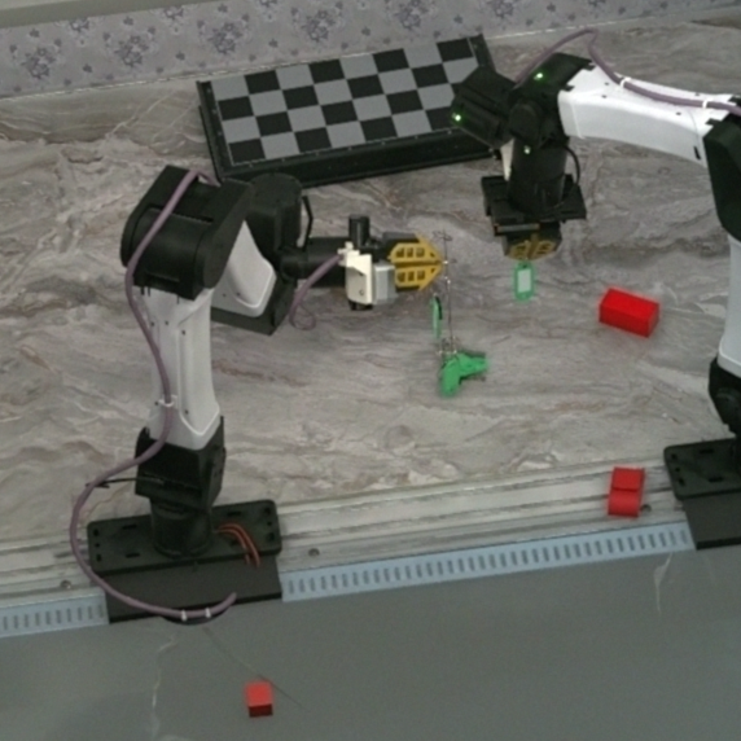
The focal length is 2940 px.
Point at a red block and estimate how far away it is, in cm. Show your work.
Pixel: (626, 314)
Edges: (600, 303), (658, 322)
Size in pixels = √((658 - 600)² + (322 - 303)²) = 61 px
Physical size ≈ 6.8 cm
Depth = focal length × physical size / size in pixels = 2940 × 6.8 / 61 = 327.7 cm
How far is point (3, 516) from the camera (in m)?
3.129
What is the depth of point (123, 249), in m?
2.829
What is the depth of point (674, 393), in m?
3.172
